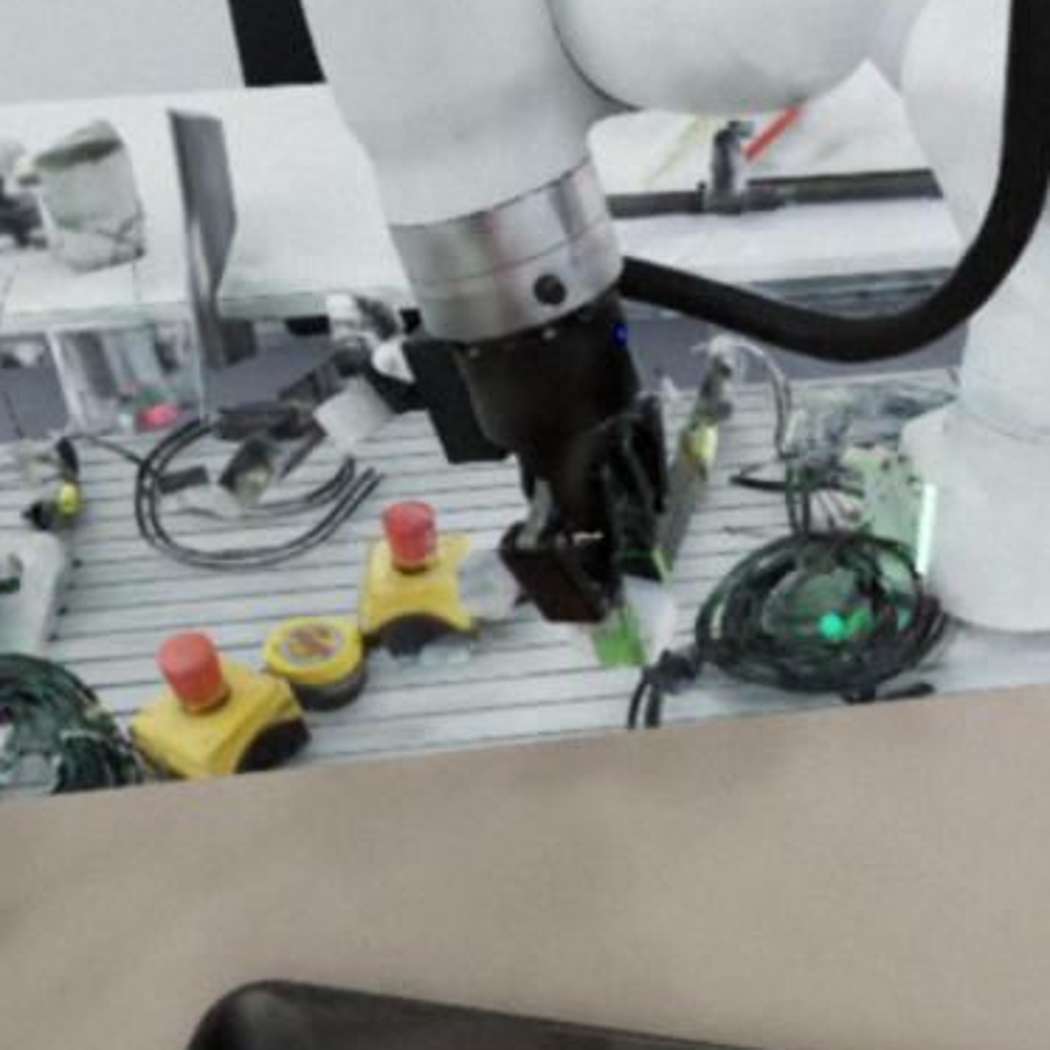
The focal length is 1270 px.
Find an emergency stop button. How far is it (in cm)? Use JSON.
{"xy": [415, 586], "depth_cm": 87.4}
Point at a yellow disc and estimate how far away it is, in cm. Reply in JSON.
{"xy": [291, 651], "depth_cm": 86.1}
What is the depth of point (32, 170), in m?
1.14
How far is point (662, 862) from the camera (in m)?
0.59
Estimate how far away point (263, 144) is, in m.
1.47
